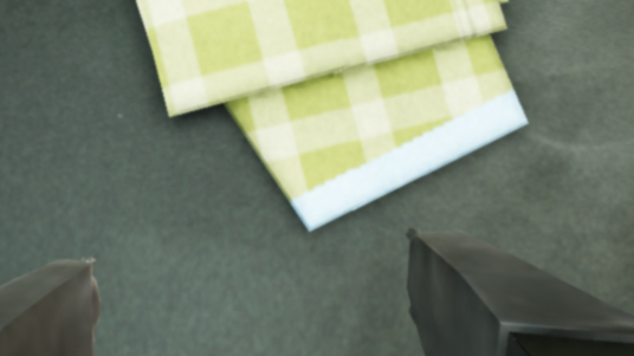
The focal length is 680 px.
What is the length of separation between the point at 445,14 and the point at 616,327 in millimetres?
235

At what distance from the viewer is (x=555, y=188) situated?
0.285 metres

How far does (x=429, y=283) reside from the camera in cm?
7.9

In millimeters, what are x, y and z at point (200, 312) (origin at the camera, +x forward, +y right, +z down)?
(279, -47, 54)

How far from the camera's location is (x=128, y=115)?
28.5 cm

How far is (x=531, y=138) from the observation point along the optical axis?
0.941 feet

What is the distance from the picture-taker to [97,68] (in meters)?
0.286

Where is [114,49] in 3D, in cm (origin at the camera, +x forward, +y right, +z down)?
(28.7, -8.6, -5.5)

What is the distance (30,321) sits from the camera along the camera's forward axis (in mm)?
69

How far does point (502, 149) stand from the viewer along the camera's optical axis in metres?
0.286

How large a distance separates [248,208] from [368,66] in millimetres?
77

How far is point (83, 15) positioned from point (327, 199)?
0.427 ft

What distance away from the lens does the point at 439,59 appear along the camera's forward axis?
11.17 inches

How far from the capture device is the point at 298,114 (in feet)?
0.921

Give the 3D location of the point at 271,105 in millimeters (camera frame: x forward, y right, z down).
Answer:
(281, -19, -30)

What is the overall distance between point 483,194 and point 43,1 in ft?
0.668
